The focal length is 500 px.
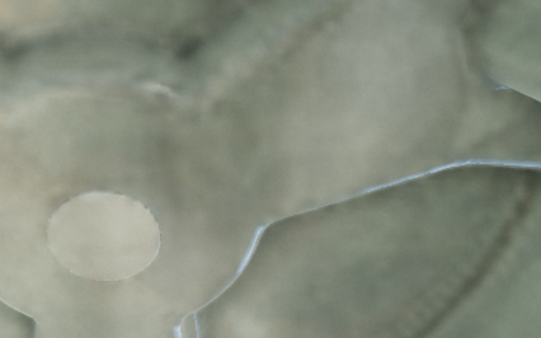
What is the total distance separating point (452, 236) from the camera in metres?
0.153

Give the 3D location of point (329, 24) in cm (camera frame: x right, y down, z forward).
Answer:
(0.9, -2.6, 9.5)

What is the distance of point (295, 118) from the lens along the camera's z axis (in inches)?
4.07

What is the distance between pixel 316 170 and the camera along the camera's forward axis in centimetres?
11.1

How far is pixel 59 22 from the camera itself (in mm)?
97

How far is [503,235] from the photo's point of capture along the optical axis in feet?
0.500

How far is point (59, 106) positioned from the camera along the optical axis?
90mm

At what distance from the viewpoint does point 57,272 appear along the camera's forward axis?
0.364 feet

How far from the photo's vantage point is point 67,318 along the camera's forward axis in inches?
4.70

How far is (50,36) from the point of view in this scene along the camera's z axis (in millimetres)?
97
